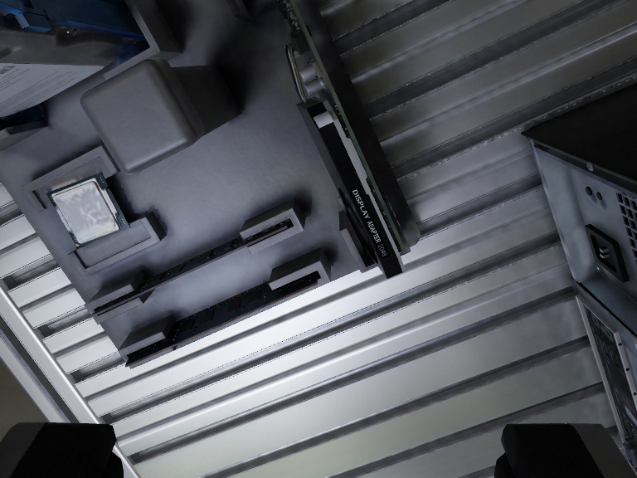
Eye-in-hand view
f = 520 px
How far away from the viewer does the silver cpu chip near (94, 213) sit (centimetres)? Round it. It's 31 centimetres away.
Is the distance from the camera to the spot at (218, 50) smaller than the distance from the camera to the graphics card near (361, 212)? no
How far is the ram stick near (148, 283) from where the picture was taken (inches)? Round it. 12 inches, roughly.
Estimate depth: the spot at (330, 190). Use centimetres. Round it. About 31 centimetres from the camera.
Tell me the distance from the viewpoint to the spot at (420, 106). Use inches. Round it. Its depth is about 12 inches.
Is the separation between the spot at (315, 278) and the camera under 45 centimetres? yes
